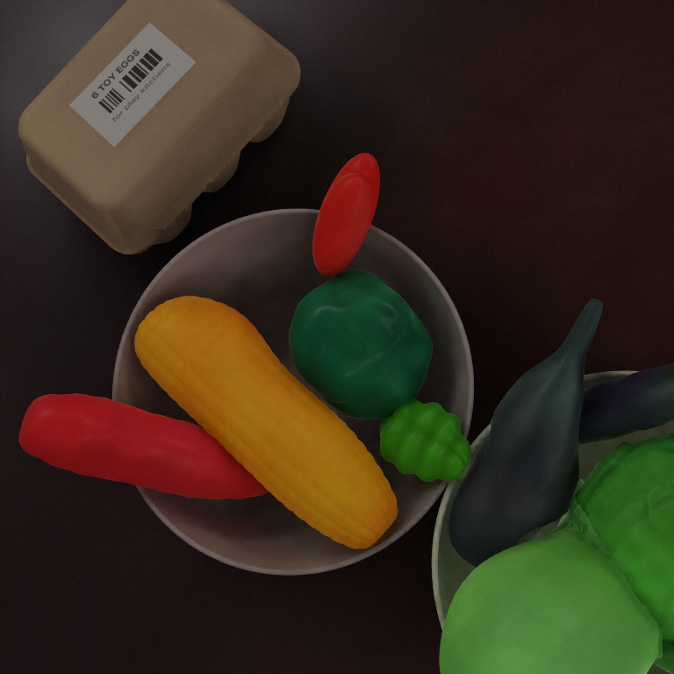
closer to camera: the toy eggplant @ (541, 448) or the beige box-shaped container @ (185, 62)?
toy eggplant
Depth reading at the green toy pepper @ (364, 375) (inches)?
12.6
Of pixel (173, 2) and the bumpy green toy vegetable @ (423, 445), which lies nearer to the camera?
bumpy green toy vegetable @ (423, 445)
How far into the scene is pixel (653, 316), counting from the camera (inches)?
15.1
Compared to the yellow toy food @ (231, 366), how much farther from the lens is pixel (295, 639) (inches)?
2.1
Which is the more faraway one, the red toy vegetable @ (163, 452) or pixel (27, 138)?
pixel (27, 138)
